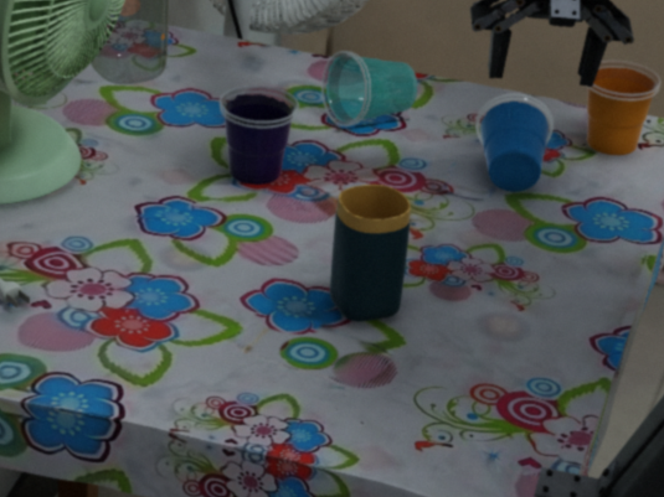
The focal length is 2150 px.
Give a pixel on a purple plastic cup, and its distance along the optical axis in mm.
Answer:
(267, 135), 2082 mm

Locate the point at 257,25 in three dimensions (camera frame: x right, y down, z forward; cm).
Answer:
(-9.7, -29.1, 279.6)

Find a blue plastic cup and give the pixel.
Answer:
[514, 160]

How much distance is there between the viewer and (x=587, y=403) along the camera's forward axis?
183.9cm

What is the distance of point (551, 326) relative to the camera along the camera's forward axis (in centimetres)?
193.9

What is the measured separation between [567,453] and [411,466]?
134 mm

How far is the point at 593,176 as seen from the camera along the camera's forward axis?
2.186 meters

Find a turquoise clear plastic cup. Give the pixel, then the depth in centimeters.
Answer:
(377, 81), 221.1 centimeters

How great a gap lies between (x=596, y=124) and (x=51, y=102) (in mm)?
564

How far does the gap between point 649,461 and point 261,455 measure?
0.600 metres

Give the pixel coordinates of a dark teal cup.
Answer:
[380,224]

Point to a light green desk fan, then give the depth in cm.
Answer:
(31,30), 188.3 cm

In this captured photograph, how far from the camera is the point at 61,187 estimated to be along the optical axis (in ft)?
6.841

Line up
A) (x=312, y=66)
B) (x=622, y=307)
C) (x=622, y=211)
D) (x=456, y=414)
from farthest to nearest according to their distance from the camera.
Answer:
(x=312, y=66) > (x=622, y=211) > (x=622, y=307) > (x=456, y=414)

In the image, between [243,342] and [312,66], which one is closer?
[243,342]

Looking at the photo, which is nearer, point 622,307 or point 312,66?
point 622,307

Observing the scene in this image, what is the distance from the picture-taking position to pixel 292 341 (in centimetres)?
188.5

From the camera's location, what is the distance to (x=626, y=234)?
2.090 meters

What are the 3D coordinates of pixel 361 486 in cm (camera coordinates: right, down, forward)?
(2.4, 19.1, 172.9)

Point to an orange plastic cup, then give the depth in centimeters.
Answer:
(634, 82), 224.2 centimeters

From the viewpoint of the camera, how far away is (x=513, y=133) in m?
2.130

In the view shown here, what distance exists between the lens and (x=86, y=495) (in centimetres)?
267.3

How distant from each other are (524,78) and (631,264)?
1.315m
